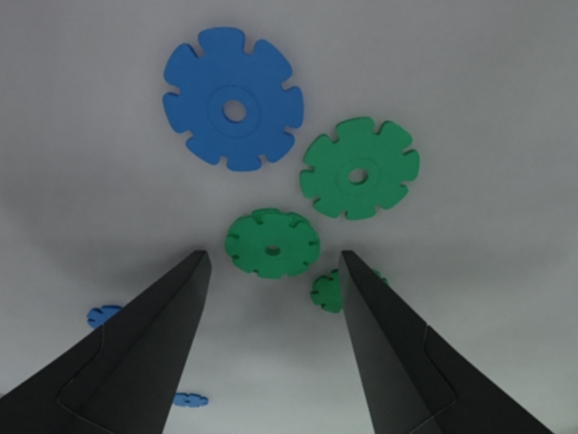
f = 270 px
**Could you tell me how far apart the green notched disc seen at (389, 165) and the blue notched disc seen at (186, 402) really are?**
approximately 9.7 in

**Which is at less depth: the blue notched disc seen at (186, 402) or the green notched disc seen at (389, 165)?**
the green notched disc

**distance from camera to pixel (540, 401)?**
approximately 8.6 in

**Please tell me the depth of pixel (30, 110) as seen from the camera.**
approximately 2.6 in

**Range to pixel (342, 187)?**
approximately 3.1 in

**What's the camera depth reading for pixel (317, 114)?**
approximately 2.6 in

